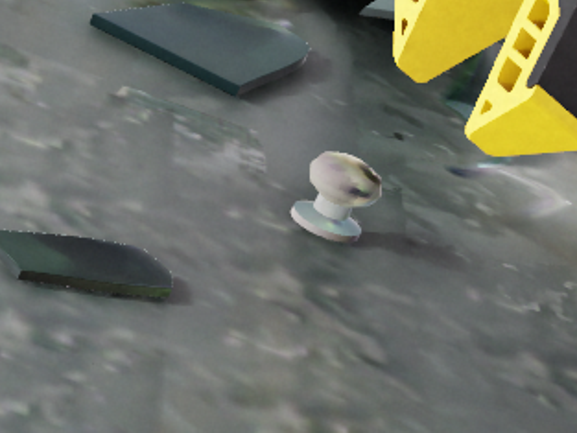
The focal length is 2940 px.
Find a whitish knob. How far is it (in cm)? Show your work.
Pixel: (332, 209)
Edges: (318, 235), (356, 158)
Apparent size = sqrt((356 - 318)^2 + (235 - 158)^2) = 86 px
Actual size: about 3.0 cm
Depth = focal length * actual size / apparent size = 2940 * 3.0 / 86 = 102.6 cm
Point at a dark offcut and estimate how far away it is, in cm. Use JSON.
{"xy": [209, 50], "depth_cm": 112.0}
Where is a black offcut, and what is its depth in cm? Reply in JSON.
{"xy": [105, 264], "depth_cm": 93.7}
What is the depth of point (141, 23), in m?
1.120
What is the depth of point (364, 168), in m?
1.019
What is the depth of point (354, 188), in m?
1.014
